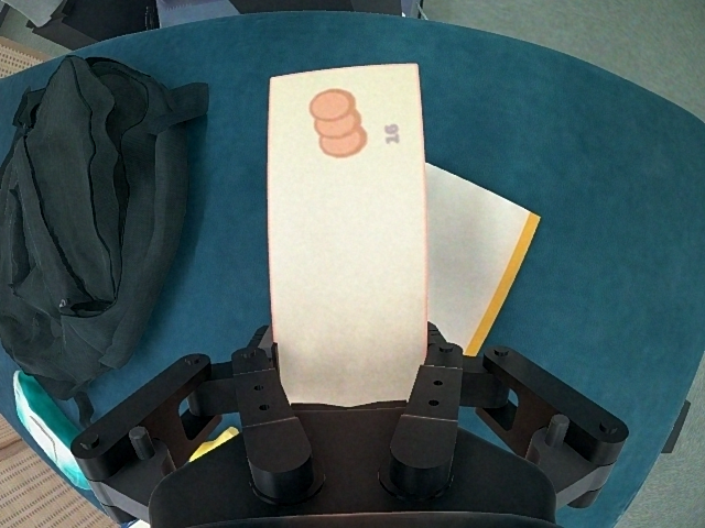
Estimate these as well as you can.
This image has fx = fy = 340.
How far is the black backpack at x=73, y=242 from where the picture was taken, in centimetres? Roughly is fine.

Roughly 25 cm from the viewpoint.

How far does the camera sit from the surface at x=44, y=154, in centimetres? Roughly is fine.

About 24 cm from the camera.

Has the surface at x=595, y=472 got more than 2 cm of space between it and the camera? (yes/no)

Yes

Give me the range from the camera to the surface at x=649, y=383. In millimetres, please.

209 mm or so.

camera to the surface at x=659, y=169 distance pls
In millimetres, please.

Approximately 197 mm.

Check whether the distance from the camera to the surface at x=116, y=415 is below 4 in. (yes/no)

Yes

